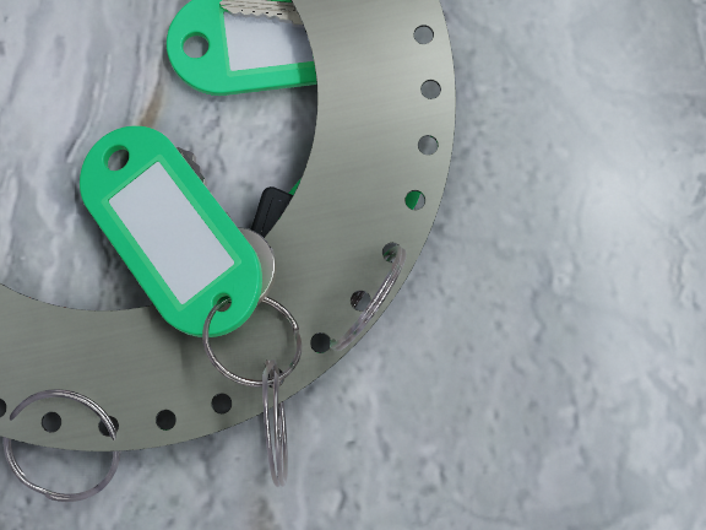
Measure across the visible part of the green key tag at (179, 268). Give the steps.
Real span ≈ 2.2 cm
Endpoints: (148, 295), (234, 223)
Span in the image = √((234 - 148)² + (295 - 223)²) = 112 px
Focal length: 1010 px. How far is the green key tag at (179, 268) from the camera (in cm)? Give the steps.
Depth = focal length × real span / span in the image = 1010 × 2.2 / 112 = 19.8 cm
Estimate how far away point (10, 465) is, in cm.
20.1
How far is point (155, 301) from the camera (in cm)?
19.5
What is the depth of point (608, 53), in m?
0.216
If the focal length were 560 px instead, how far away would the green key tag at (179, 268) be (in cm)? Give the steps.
Depth = focal length × real span / span in the image = 560 × 2.2 / 112 = 11.0 cm
